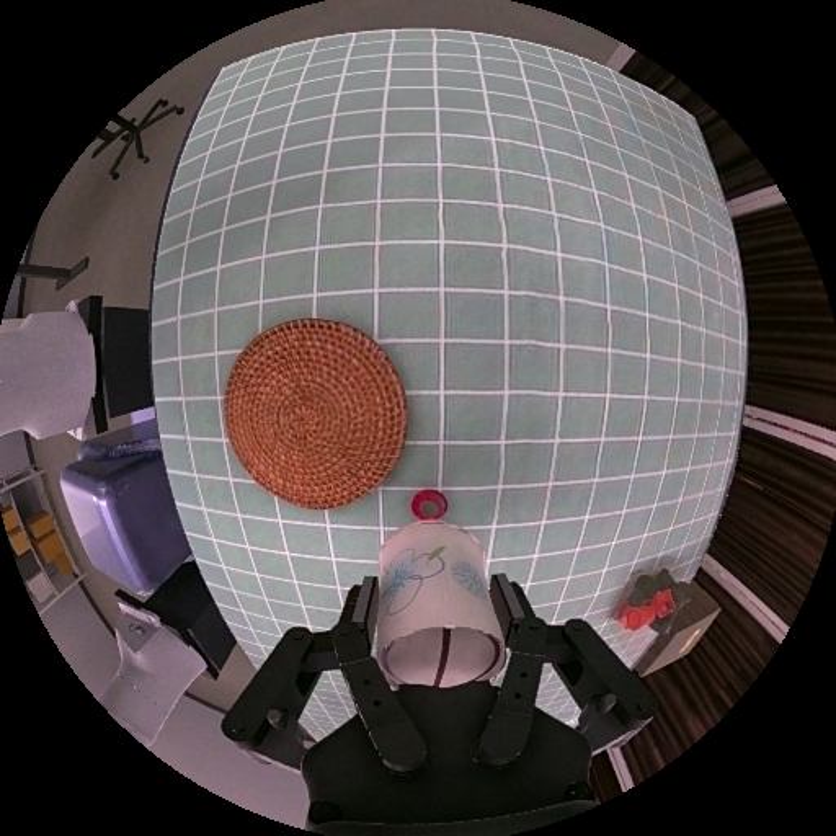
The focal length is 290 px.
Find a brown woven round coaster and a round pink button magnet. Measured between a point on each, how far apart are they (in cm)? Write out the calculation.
Brown woven round coaster: at (350, 405), depth ≈ 20.8 cm
Round pink button magnet: at (422, 500), depth ≈ 22.8 cm
Difference in the image plane ≈ 9.1 cm
Depth difference = 22.8 - 20.8 = 2.0 cm
Distance = √(difference in the image plane² + depth difference²) = √(9.1² + 2.0²) = 9.3 cm
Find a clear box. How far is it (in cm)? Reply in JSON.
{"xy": [673, 616], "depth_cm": 17.4}
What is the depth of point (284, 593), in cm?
25.8
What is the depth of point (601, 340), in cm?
20.4
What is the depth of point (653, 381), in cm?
20.9
